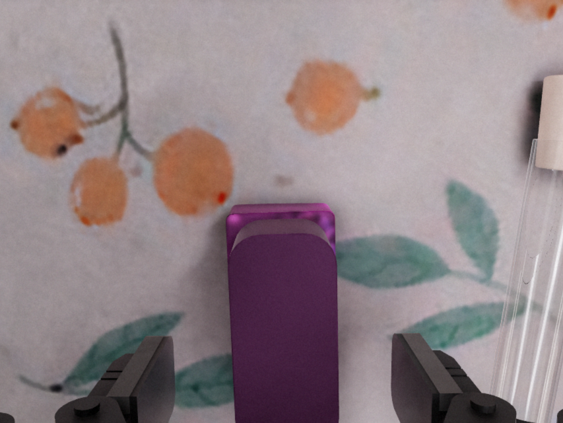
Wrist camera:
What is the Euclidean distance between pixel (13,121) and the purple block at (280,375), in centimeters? 11.6 centimeters
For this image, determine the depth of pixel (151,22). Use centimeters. 16.3 centimeters
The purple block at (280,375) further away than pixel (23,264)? no
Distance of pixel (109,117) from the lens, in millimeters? 167 millimeters
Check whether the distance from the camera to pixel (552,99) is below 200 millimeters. yes
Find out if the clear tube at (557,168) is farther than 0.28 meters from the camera no
